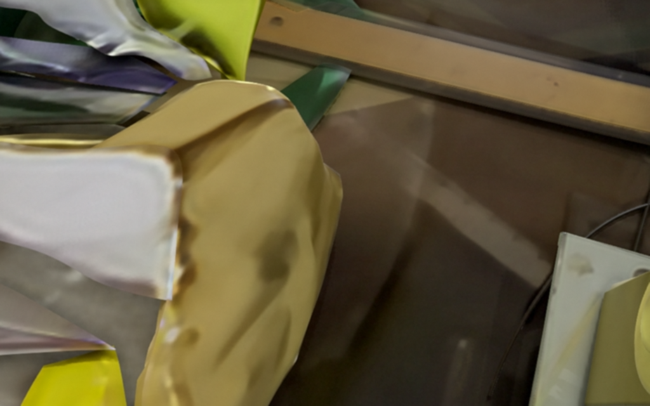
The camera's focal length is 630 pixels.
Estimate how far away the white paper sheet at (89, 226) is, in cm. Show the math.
Physical size ~ 8.0 cm
Edge pixels: (89, 277), (91, 148)
Apparent size = sqrt((91 - 89)**2 + (277 - 148)**2) = 129 px
Depth = focal length * physical size / apparent size = 630 * 8.0 / 129 = 39.1 cm
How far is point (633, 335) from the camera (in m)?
0.366
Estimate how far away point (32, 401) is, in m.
0.380
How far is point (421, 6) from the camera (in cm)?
59.8
